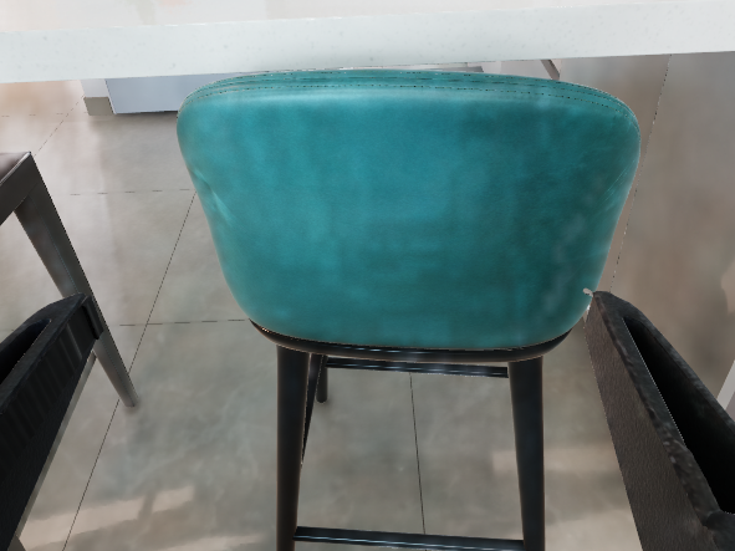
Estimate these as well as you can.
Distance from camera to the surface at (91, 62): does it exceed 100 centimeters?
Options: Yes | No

No

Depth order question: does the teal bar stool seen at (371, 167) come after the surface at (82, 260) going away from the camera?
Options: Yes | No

No

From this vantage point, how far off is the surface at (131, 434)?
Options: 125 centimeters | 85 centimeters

125 centimeters

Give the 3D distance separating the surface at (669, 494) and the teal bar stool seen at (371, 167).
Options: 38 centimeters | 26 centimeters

38 centimeters

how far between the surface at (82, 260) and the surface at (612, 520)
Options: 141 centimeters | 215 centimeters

141 centimeters

